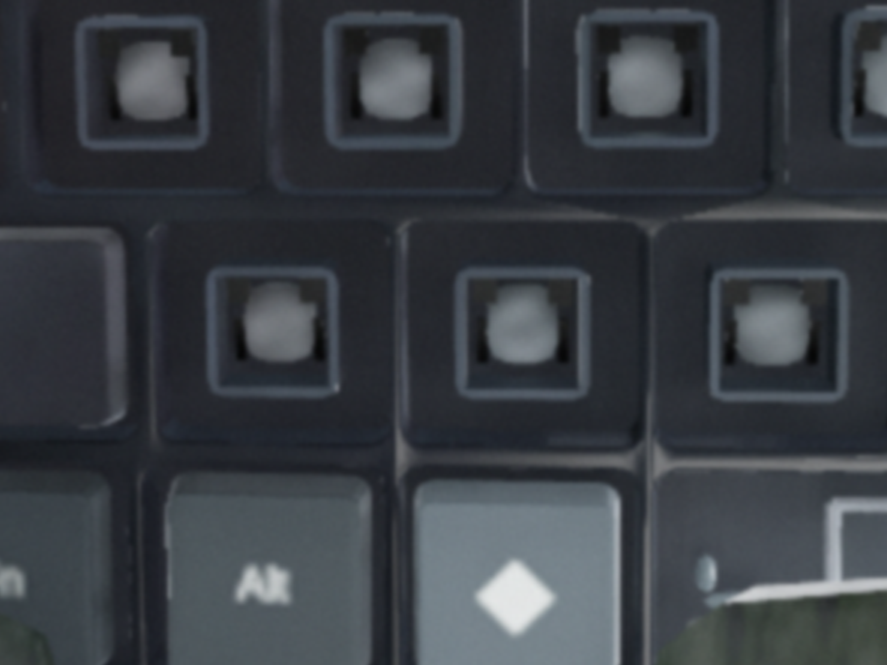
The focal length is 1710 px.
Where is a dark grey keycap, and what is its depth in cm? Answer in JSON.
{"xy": [229, 585], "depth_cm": 13.0}
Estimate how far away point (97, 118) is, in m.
0.134
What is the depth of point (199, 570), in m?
0.130
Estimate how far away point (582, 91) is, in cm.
12.7
